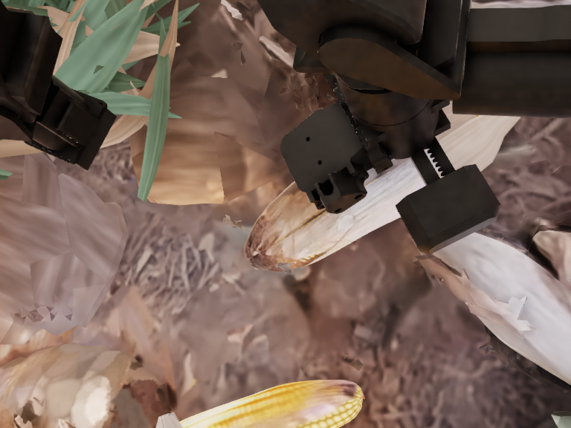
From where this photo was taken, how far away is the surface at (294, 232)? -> Around 50.7 centimeters
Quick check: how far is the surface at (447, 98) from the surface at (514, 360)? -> Around 26.7 centimeters
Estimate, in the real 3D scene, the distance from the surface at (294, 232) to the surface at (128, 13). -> Around 32.2 centimeters
